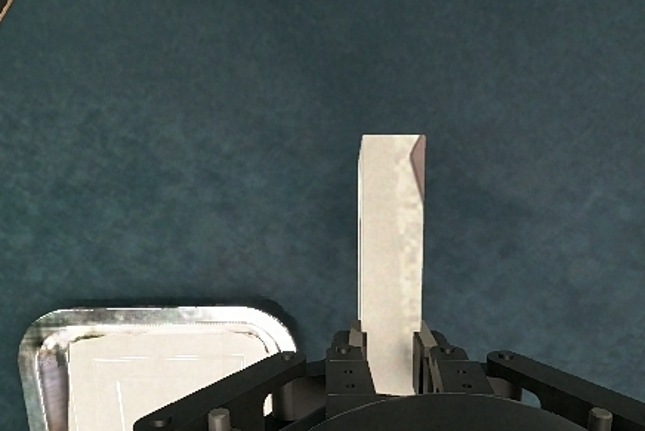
[request] 19 cm forward along the gripper axis — would that still leave it short of the silver tray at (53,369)? Return a boolean.
[reply] false
[request] I need to line up with the silver tray. How far sideways? Roughly is fine. Tell me briefly.
[reply] Just about 22 cm left.
[request] Estimate the vertical offset, in the end effector's frame, from the end-effector axis to the silver tray. Roughly is fine. Answer in a sentence.
[reply] That's 6 cm down, gripper frame.
